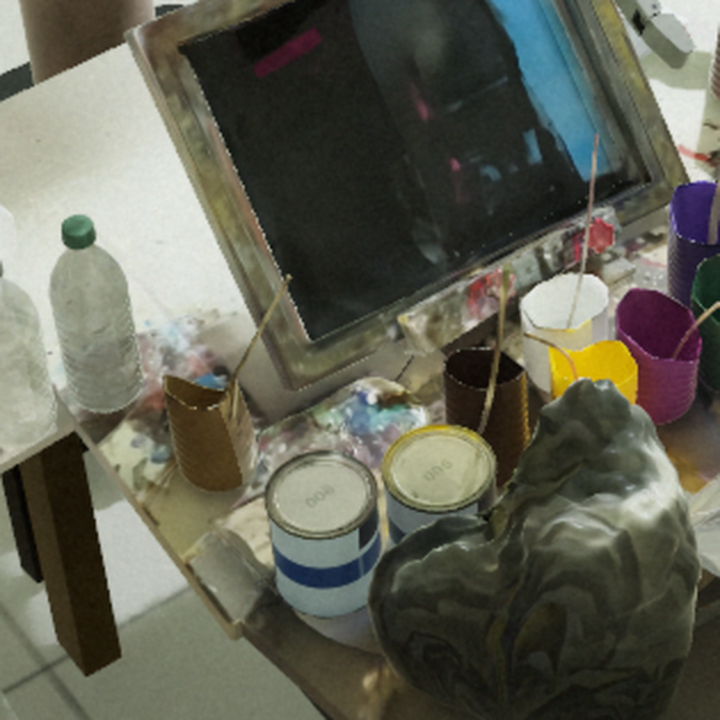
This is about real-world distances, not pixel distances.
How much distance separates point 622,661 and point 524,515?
0.452 feet

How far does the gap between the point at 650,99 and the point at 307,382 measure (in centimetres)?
44.5

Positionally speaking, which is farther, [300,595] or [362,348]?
[362,348]

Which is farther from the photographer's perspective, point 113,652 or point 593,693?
point 113,652

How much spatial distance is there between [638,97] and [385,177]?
0.267m

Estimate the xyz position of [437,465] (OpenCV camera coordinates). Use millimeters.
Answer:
(67, 90, 2648)

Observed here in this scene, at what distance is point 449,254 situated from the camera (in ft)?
9.549

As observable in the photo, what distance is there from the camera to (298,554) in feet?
8.620

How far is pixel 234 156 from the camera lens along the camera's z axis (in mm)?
2827

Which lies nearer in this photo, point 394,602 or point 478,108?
point 394,602

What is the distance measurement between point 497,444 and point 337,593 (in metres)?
0.204

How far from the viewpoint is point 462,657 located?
250.3 centimetres

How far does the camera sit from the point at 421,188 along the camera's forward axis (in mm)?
2898

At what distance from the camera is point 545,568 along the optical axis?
7.863ft

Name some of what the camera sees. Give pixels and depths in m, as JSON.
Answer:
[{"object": "brown cup", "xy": [202, 460], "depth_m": 2.759}]

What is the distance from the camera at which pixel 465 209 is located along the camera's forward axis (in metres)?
2.917

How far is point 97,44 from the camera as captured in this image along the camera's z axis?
3.551 m

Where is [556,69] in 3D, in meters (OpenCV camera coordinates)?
(0.189, -0.279, 2.952)
